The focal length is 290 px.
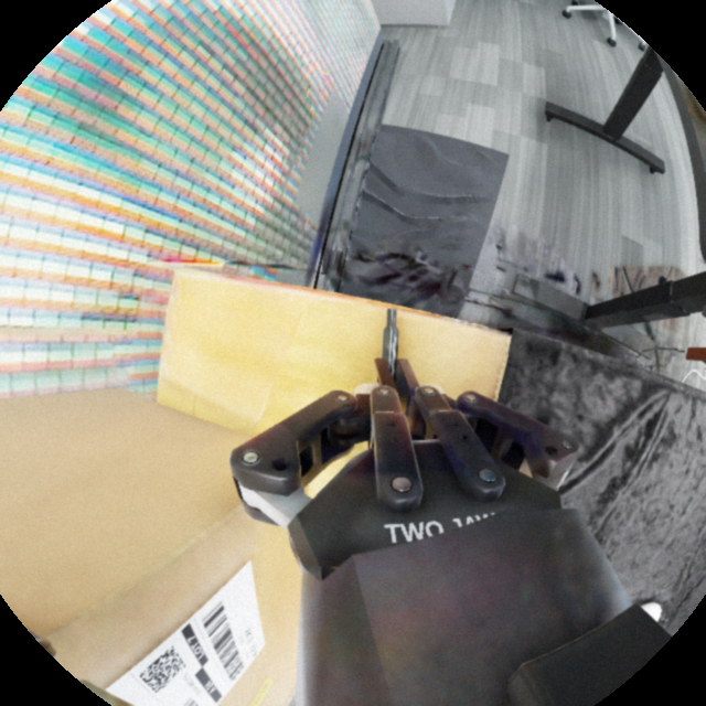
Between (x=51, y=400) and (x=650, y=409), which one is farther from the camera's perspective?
(x=51, y=400)

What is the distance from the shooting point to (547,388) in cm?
15.2

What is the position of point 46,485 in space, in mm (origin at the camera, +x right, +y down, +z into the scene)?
(-147, 64, 75)

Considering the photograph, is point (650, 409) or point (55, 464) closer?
point (55, 464)

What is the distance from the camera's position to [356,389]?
0.448ft

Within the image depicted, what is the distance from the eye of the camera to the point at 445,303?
991mm

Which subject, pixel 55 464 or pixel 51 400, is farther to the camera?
pixel 51 400

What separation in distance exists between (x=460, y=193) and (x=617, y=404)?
1.091 m

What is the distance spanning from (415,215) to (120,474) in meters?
1.150

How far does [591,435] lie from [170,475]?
0.822 feet

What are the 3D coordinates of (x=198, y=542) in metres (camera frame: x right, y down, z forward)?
(-0.062, 0.076, 0.090)

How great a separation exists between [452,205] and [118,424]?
3.830 feet

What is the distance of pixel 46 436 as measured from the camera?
0.366ft

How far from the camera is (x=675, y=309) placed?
0.348m

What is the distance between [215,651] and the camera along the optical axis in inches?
3.30

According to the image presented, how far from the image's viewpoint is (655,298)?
15.50 inches

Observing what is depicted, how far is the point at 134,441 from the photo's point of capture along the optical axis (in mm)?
151
